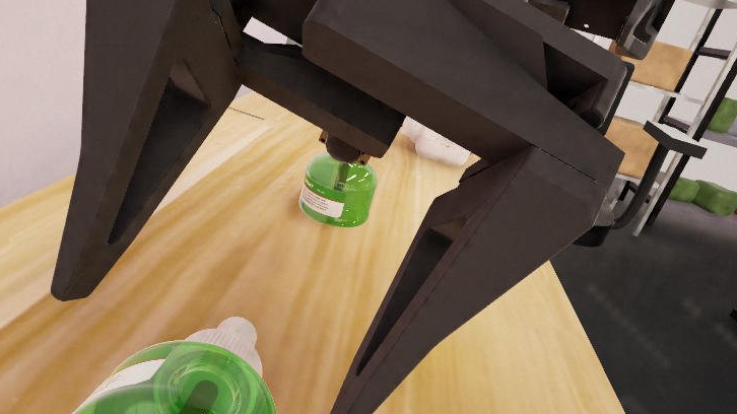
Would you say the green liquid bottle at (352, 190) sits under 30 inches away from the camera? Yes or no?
yes
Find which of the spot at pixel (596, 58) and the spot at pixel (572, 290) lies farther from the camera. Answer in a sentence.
The more distant is the spot at pixel (572, 290).
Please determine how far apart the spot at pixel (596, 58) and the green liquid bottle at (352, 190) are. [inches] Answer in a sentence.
My estimate is 7.6 inches.
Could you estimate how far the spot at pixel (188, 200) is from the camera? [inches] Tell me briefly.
Roughly 10.9 inches from the viewpoint.
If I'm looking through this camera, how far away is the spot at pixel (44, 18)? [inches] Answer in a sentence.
I'd say 10.0 inches.
